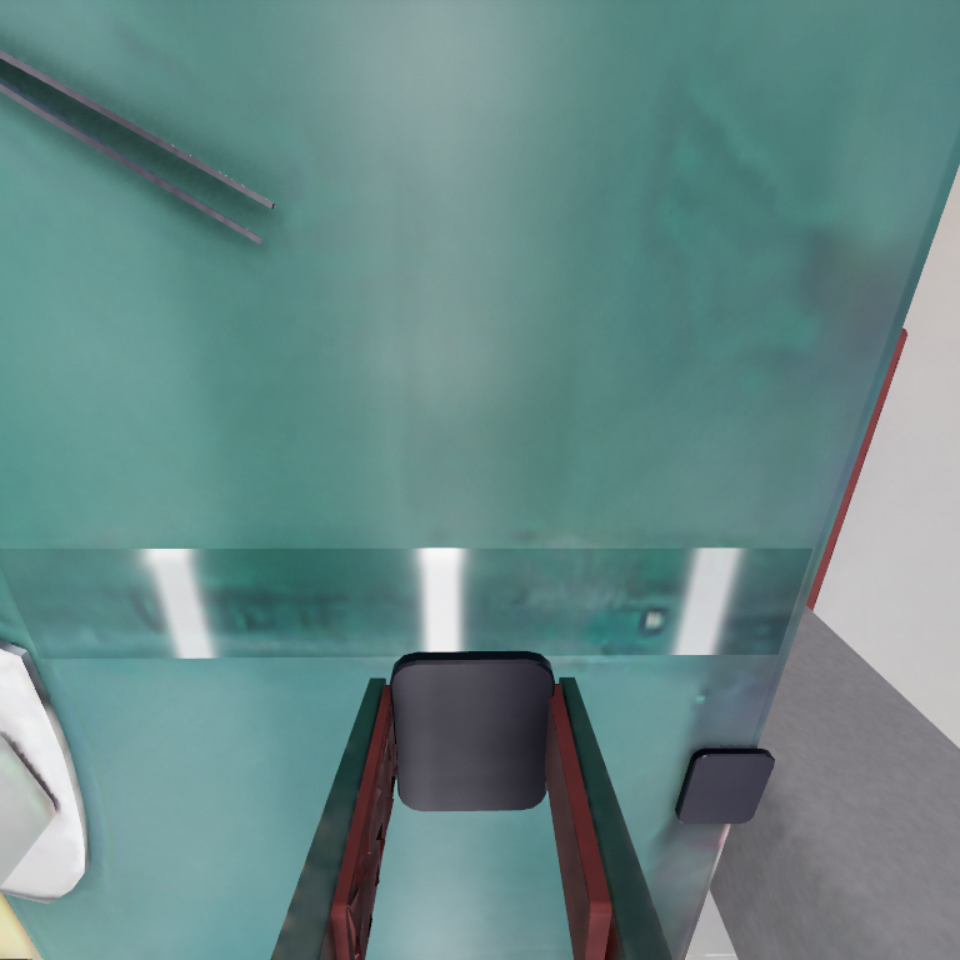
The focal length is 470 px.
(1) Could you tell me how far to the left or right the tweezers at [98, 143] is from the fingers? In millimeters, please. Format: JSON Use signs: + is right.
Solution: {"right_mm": -85}
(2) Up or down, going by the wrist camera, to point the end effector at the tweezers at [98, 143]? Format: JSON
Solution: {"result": "up"}
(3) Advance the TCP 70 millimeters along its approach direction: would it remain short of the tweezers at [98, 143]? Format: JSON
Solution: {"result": false}
